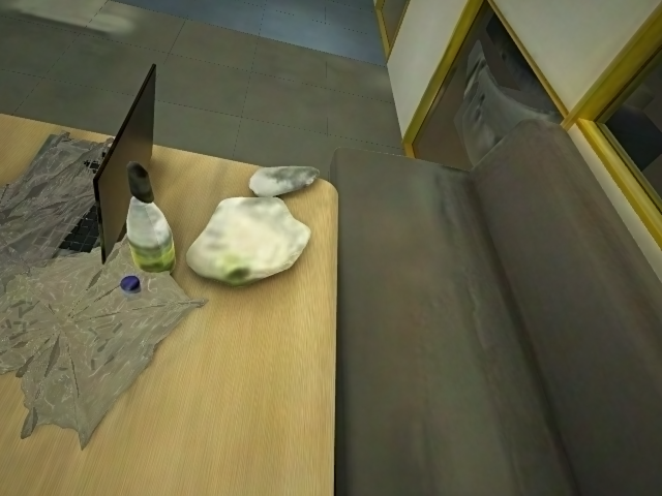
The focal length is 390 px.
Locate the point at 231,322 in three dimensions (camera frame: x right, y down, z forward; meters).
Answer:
(-0.167, 0.126, 0.652)

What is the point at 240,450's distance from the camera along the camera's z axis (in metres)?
0.544

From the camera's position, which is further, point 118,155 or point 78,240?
point 78,240

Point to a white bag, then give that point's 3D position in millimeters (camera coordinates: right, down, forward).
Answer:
(233, 236), at (-173, -21, 688)

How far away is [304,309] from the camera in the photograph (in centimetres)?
70.1

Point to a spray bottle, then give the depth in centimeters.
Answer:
(143,215), 56.9 centimeters

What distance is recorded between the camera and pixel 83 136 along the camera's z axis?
0.818 meters

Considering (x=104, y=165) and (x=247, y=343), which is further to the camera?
(x=247, y=343)

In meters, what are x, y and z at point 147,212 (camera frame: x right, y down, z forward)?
(-0.269, -0.052, 0.570)

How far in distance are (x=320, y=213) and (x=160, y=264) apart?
35.0 centimetres

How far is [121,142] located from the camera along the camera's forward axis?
554mm

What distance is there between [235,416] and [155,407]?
0.112 meters

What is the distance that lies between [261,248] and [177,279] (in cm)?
15.3

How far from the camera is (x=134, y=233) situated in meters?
0.582

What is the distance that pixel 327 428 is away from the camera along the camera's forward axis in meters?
0.589

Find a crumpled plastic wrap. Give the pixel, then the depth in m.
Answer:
(65,300), 0.589 m

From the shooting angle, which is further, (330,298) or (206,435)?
(330,298)

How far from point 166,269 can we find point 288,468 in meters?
0.367

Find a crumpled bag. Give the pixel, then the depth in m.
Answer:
(278, 184), 0.837 m

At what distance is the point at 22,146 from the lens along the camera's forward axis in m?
0.765

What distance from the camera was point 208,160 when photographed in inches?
34.10
